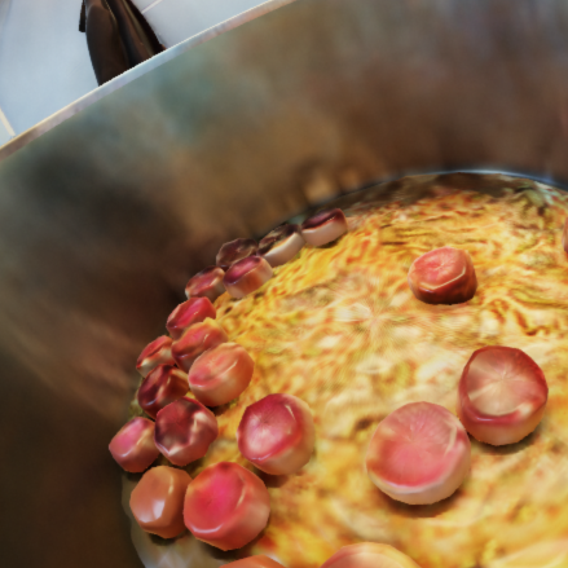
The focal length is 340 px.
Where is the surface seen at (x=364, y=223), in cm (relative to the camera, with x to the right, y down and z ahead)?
(3.4, -2.6, 14.3)

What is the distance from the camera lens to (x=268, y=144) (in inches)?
6.44

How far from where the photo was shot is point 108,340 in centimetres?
12.5

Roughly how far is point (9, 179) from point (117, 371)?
0.086 meters

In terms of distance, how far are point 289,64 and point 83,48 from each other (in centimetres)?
48.2

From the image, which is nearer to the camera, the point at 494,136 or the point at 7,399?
the point at 7,399

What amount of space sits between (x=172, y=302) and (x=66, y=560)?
123mm

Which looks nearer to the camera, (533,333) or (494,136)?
(533,333)

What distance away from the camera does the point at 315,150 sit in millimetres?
167

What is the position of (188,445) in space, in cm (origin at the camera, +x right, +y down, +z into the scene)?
(-2.7, 4.2, 8.2)

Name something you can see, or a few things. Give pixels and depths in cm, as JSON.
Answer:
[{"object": "sausage slice", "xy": [403, 463], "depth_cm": 5.3}, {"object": "dark brown hanging apron", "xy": [126, 27], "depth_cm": 33.1}]

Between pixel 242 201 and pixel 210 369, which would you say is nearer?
pixel 210 369

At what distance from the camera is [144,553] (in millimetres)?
67

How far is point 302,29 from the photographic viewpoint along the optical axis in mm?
131

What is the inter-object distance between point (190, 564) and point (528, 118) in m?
0.184

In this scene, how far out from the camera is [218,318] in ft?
0.450

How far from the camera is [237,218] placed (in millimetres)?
175

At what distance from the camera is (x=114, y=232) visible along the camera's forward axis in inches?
5.35
